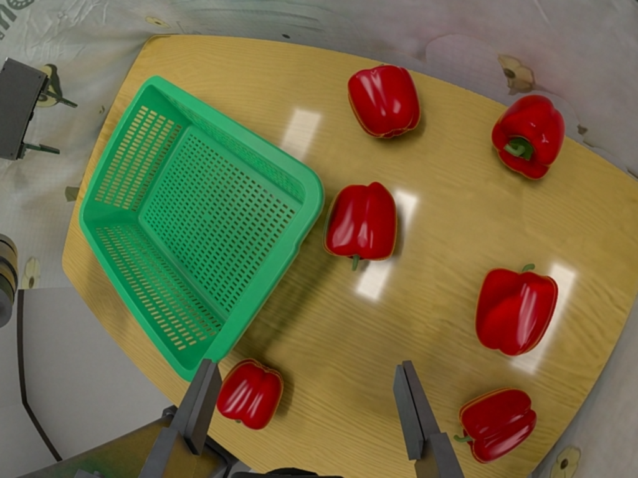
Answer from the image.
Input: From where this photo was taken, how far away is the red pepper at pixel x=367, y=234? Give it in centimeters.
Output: ~27.2 cm.
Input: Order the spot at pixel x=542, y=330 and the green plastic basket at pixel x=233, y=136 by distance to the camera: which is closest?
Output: The spot at pixel x=542, y=330.
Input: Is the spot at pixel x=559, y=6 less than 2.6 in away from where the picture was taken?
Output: No.
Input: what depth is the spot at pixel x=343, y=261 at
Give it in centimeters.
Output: ~35.1 cm.
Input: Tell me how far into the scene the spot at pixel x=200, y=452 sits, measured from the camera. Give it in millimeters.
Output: ~94 mm.
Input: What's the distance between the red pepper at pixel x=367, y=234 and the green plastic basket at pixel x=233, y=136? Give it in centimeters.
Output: ~16.1 cm.
